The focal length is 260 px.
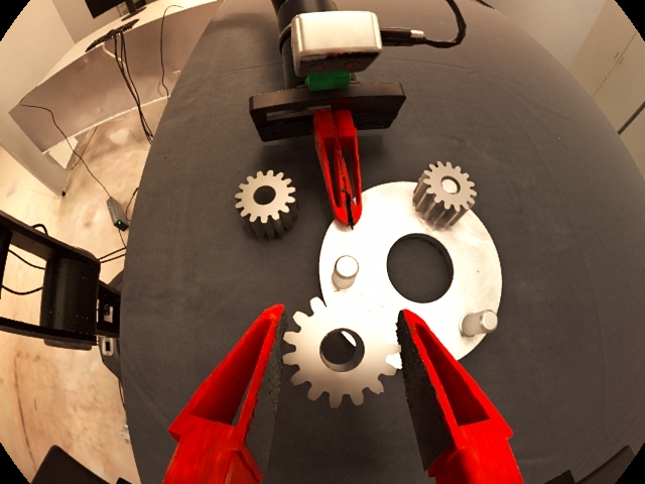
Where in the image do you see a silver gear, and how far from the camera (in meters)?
(312, 359), 0.083 meters

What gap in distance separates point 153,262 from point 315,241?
0.429 ft

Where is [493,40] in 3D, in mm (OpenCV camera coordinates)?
(365, -429, 355)

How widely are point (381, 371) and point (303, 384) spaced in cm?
8.7

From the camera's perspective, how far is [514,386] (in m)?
0.140

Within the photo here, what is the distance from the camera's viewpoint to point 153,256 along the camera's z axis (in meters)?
0.180

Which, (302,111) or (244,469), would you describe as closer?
(244,469)

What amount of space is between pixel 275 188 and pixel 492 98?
0.314 meters

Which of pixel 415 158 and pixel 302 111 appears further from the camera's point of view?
pixel 415 158

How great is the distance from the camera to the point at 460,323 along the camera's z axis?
0.500 ft

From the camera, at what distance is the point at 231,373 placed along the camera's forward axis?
0.065 metres

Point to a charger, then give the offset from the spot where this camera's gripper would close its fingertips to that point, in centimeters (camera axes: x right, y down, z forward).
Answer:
[115,209], offset (-118.9, -22.1, 105.9)

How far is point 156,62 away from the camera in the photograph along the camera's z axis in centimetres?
84.6

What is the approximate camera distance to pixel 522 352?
149 mm

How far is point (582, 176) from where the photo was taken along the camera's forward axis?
0.218 metres

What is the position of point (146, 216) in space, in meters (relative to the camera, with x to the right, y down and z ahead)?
(-0.155, -0.023, 0.193)

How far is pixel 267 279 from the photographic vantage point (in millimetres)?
174

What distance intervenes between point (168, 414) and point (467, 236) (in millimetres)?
256

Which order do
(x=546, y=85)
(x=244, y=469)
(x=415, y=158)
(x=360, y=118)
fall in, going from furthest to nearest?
1. (x=546, y=85)
2. (x=415, y=158)
3. (x=360, y=118)
4. (x=244, y=469)
